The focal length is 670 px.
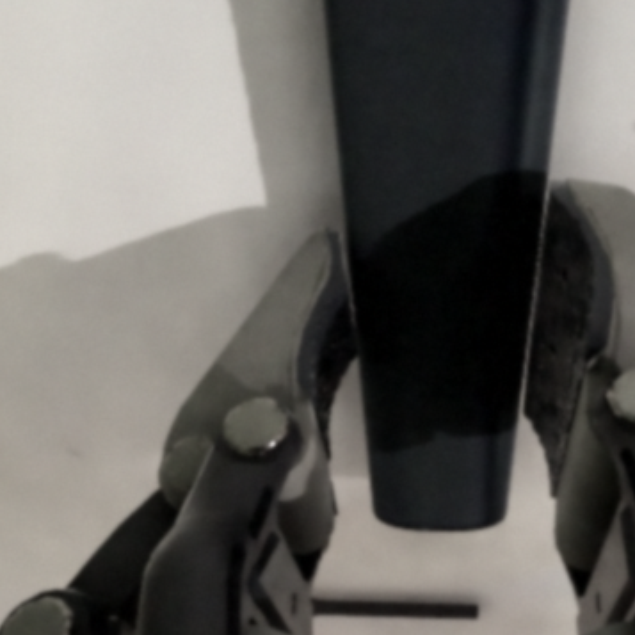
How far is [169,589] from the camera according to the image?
67mm

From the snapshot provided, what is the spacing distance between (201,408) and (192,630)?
39mm

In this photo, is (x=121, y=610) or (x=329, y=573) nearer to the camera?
(x=121, y=610)

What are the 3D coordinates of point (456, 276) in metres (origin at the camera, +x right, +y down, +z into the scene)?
(0.024, -0.007, 0.114)

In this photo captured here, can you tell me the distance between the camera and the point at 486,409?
0.136 m

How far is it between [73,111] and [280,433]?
8.0 cm

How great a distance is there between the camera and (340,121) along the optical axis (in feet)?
0.336

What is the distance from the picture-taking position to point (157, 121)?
12.9 cm

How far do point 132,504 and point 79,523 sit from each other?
2.2 cm

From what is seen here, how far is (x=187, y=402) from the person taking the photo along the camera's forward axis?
3.97 inches

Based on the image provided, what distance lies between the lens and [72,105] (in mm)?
130

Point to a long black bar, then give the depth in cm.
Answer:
(426,226), 10.9 cm

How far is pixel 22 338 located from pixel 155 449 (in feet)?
0.150

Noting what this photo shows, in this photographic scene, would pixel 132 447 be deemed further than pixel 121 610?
Yes

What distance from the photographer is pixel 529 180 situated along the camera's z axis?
0.102m

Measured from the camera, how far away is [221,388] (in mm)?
101

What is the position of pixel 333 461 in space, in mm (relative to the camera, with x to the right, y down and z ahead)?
(6, 40, 190)

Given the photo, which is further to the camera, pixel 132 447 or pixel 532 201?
pixel 132 447
